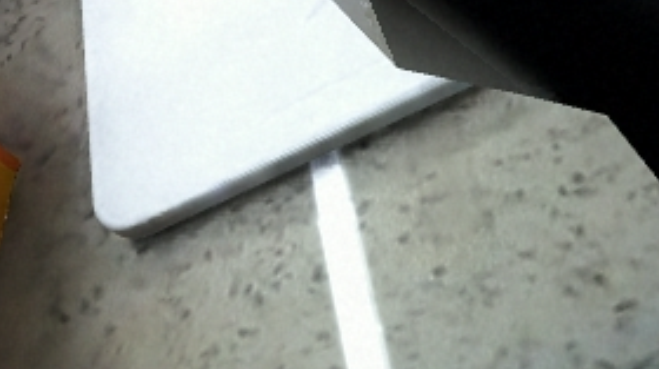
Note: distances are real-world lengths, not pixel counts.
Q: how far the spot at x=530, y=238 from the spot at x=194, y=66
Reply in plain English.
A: The distance of the spot at x=530, y=238 from the spot at x=194, y=66 is about 123 millimeters.
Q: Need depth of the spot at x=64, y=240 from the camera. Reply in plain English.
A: The camera is separated from the spot at x=64, y=240 by 340 millimeters.
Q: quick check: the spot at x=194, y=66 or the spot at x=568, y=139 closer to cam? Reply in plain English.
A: Of the spot at x=194, y=66 and the spot at x=568, y=139, the shallower in depth is the spot at x=568, y=139.
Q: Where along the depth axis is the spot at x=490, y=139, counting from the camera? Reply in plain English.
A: The spot at x=490, y=139 has a depth from the camera of 278 millimeters.
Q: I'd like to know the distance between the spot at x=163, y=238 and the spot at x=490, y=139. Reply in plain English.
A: The straight-line distance between the spot at x=163, y=238 and the spot at x=490, y=139 is 100 millimeters.
